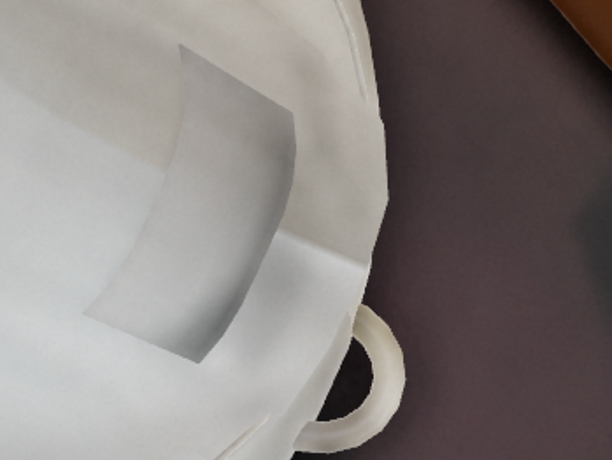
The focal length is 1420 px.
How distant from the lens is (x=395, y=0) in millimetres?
223

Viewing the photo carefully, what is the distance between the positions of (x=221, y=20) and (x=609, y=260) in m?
0.075

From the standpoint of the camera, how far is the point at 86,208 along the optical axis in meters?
0.151

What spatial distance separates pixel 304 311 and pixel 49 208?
4.2cm

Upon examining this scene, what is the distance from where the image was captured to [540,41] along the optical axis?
0.222 meters

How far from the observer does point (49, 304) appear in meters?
0.153

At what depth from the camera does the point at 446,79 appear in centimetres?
22.0

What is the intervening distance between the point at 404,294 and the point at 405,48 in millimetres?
39

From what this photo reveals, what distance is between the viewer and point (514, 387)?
0.210 m

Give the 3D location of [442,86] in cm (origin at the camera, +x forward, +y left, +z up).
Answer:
(22.0, -2.1, 2.2)

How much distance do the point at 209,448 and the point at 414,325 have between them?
4.7 cm

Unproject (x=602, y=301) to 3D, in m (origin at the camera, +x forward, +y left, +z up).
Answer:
(0.213, -0.045, -0.011)

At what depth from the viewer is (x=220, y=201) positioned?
165 millimetres

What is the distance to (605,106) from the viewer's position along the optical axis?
0.720 feet

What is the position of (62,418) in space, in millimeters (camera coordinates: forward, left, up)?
(165, 28, -22)

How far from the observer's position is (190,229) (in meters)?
0.162
